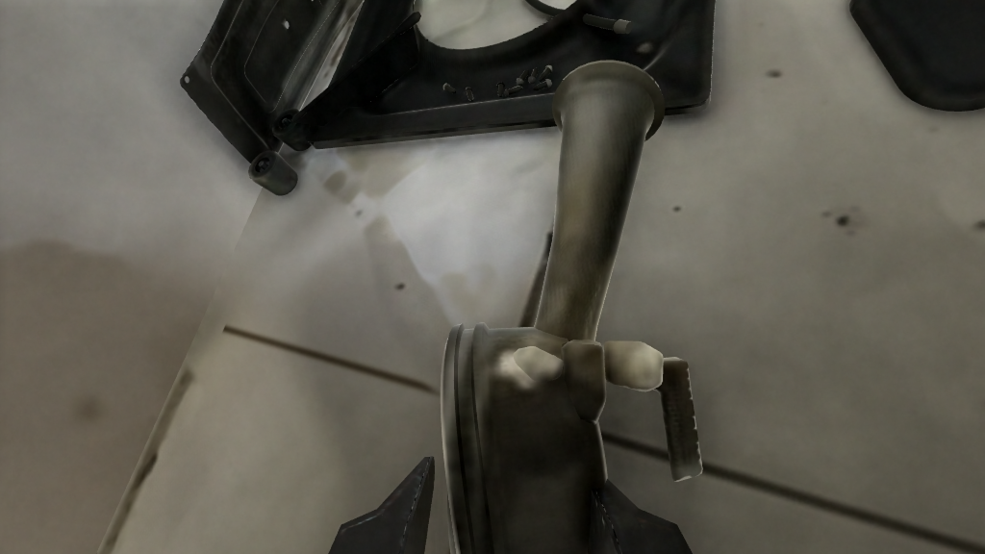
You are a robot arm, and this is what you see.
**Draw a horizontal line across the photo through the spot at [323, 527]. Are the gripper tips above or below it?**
above

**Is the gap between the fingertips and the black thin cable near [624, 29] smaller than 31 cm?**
yes

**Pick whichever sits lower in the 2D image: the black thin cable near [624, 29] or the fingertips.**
the fingertips

